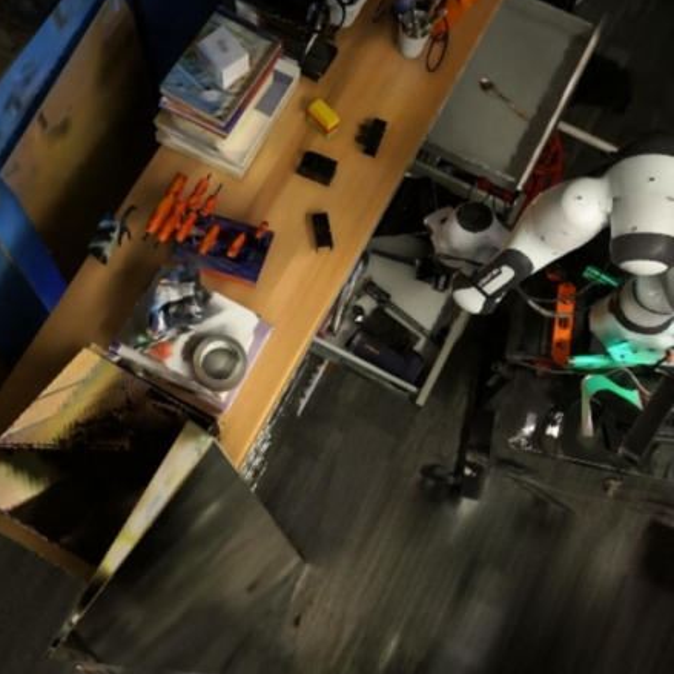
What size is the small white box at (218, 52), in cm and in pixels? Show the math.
Real size ≈ 10.5 cm
Endpoints: (205, 37), (239, 78)
Size in pixels = √((239 - 205)² + (78 - 37)²) = 53 px
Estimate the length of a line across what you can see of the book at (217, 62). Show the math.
Real size ≈ 16.6 cm
Endpoints: (190, 44), (252, 87)
Size in pixels = √((252 - 190)² + (87 - 44)²) = 75 px
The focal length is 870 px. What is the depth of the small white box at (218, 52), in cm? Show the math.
Depth = focal length × real size / size in pixels = 870 × 10.5 / 53 = 172.4 cm
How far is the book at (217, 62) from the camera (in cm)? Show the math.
Depth = focal length × real size / size in pixels = 870 × 16.6 / 75 = 192.6 cm
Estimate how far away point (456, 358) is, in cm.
278.8
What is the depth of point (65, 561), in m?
1.663
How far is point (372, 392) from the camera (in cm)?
274.7
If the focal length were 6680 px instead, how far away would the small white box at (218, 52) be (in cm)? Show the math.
Depth = focal length × real size / size in pixels = 6680 × 10.5 / 53 = 1323.4 cm
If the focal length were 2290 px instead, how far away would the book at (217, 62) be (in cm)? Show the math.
Depth = focal length × real size / size in pixels = 2290 × 16.6 / 75 = 506.9 cm
